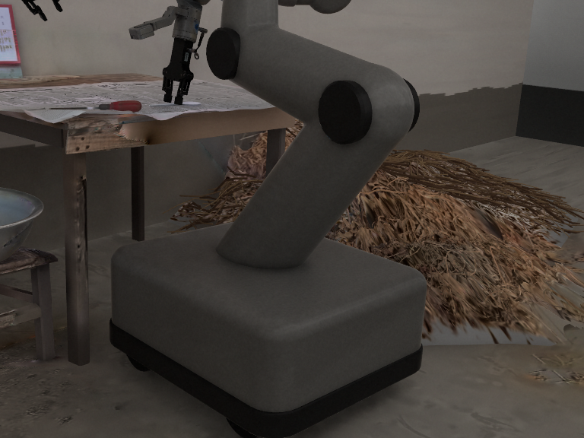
| range to the wooden chair at pixel 41,313 | 1.69 m |
| range to pixel 172,367 | 1.52 m |
| range to pixel 182,277 | 1.49 m |
